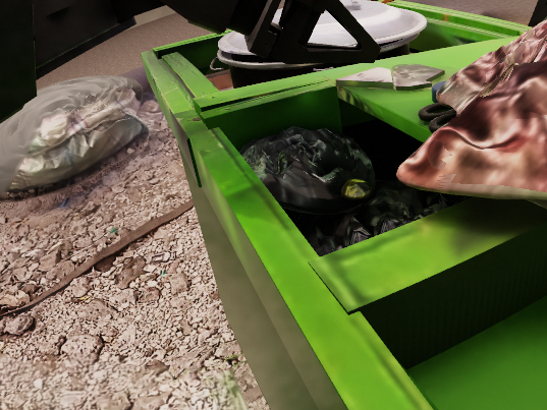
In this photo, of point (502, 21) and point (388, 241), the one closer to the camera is point (388, 241).
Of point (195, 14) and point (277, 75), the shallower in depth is point (195, 14).
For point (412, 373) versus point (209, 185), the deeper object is point (209, 185).
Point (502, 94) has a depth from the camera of 0.238 metres.
